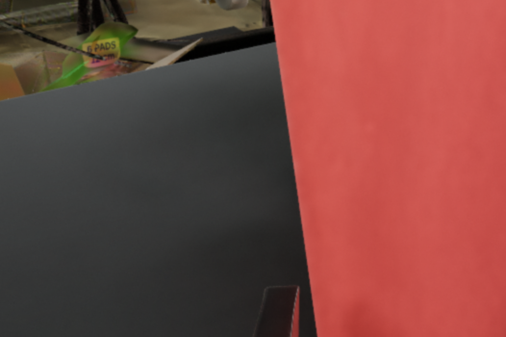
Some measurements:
Compared with the fingertips, the point at [49, 135] sits off to the side by 18.7 centimetres to the left.
To line up with the point at [226, 265], the gripper must shift left.
To be level with the point at [226, 265], the gripper must still advance 11.2 centimetres.
The along-axis distance from the fingertips to the point at [49, 135] works out to 22.0 centimetres.
